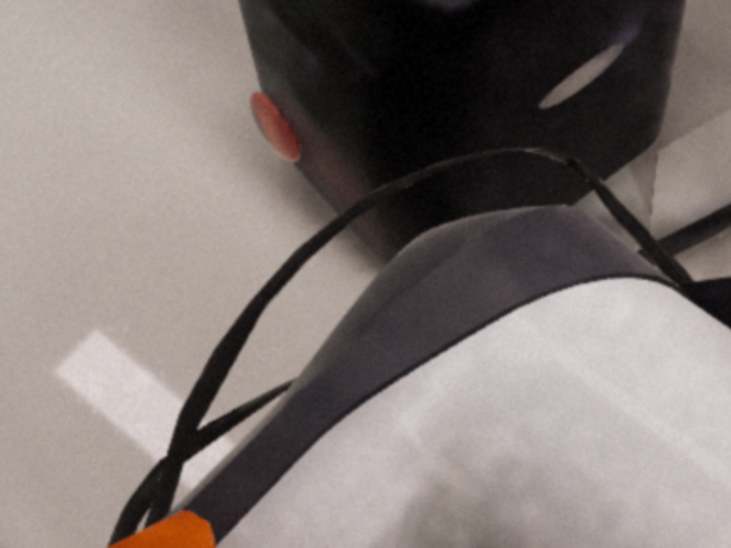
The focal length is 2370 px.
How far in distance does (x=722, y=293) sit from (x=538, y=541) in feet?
0.592

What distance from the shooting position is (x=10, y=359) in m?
0.955

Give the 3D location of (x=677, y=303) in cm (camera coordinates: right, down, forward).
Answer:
(6.9, 0.6, 52.2)

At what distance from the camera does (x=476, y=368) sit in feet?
1.633

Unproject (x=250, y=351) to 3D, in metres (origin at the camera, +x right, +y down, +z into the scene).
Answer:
(-0.046, 0.031, 0.950)

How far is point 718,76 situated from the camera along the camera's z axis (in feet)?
3.244

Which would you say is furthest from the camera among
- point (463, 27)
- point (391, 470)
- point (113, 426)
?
point (113, 426)

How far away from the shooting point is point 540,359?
1.635 feet

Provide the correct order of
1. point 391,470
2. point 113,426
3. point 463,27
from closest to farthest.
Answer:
point 391,470, point 463,27, point 113,426

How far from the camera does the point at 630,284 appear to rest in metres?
0.519

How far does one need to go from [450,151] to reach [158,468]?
244 mm

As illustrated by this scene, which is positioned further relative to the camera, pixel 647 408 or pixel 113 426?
pixel 113 426

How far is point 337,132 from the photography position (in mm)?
860

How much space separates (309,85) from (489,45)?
9.0 centimetres

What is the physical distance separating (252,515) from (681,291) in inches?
5.03

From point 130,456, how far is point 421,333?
449 mm

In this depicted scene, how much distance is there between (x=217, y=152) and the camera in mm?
989

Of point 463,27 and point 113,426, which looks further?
point 113,426

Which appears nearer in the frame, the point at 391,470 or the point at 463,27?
the point at 391,470

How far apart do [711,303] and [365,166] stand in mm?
232

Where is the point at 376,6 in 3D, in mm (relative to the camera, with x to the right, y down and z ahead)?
(4, -87, 769)

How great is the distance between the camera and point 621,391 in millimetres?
494

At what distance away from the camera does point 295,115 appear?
0.899 m
